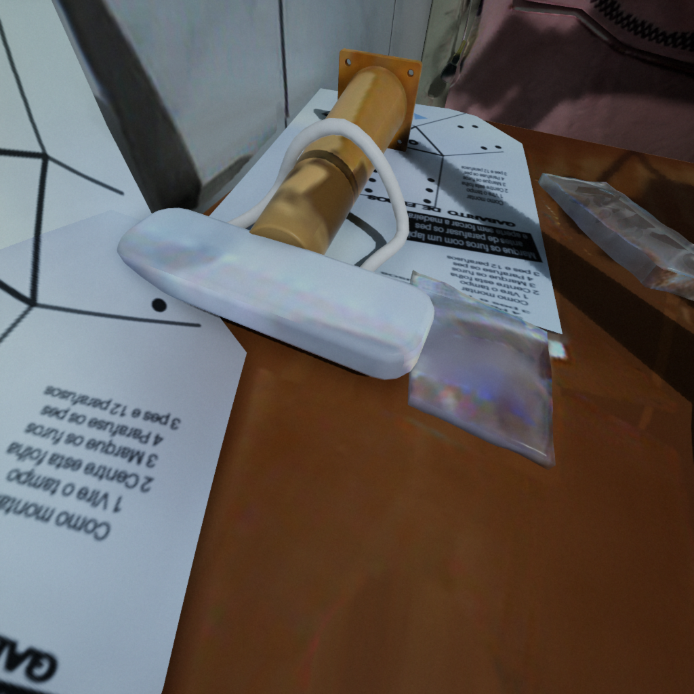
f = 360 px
Operator: Find the distance between the white elongated block seen at <193, 245> and the camera.
Robot: 16.1 cm
Operator: Compute the depth of the clear bag seen at <495, 358> in camera coordinates.
Robot: 15.1 cm
Operator: Order the spot at pixel <34, 62> and the spot at pixel <156, 680> by distance to the camera: which is closest?
Robot: the spot at pixel <156, 680>
